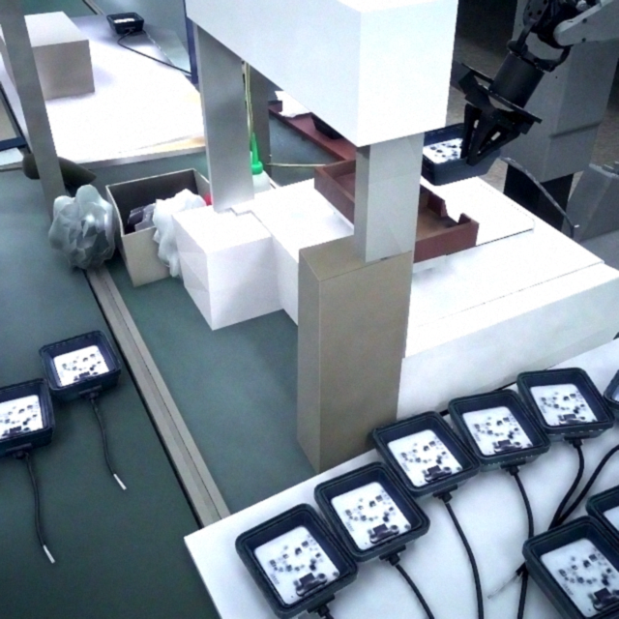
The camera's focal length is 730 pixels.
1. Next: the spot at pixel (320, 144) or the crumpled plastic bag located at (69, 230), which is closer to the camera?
crumpled plastic bag located at (69, 230)
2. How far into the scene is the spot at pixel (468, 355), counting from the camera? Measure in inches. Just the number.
40.1
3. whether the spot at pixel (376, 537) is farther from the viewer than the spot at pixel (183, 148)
No
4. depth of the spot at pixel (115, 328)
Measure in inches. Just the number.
48.8
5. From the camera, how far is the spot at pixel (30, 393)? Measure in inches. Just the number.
43.0
